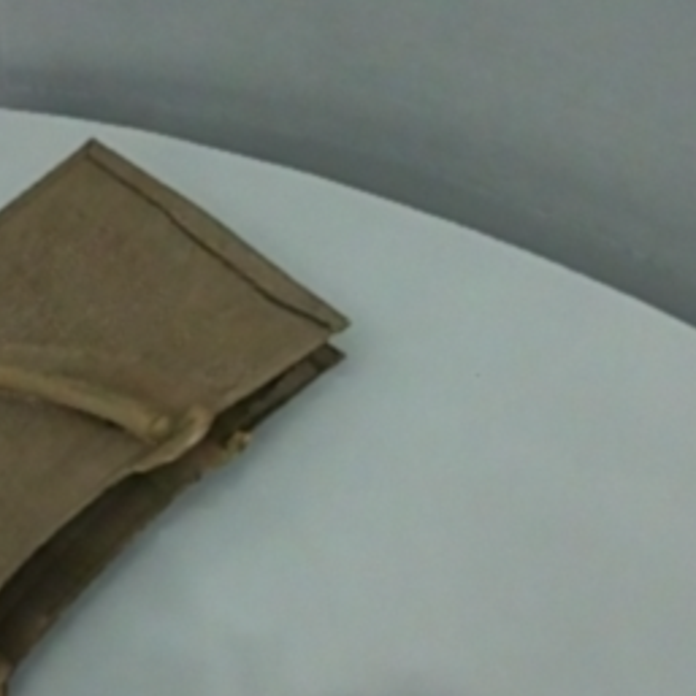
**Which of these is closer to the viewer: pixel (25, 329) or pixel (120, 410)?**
pixel (120, 410)

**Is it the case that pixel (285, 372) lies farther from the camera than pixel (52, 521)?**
Yes.

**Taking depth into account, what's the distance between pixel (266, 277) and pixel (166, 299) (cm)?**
5.7

